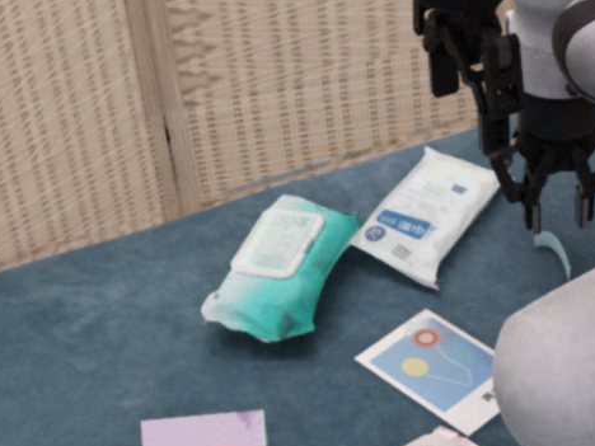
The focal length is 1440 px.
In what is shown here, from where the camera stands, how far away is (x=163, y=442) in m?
1.23

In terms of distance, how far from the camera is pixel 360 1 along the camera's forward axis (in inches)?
84.00

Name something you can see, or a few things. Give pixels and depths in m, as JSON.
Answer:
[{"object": "green wet wipes pack", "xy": [272, 290], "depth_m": 1.357}]

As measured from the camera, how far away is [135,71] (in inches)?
83.91

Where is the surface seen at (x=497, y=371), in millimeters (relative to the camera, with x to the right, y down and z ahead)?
(110, 82, 789)

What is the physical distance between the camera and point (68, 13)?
77.50 inches

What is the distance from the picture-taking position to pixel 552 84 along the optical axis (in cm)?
123.1

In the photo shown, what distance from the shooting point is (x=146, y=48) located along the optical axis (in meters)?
2.13

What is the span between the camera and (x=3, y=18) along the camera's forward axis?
186.4cm

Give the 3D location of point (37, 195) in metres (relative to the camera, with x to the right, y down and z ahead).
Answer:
(-0.363, -0.039, 2.021)

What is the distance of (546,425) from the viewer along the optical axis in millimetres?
758

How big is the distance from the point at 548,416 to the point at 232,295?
25.02 inches
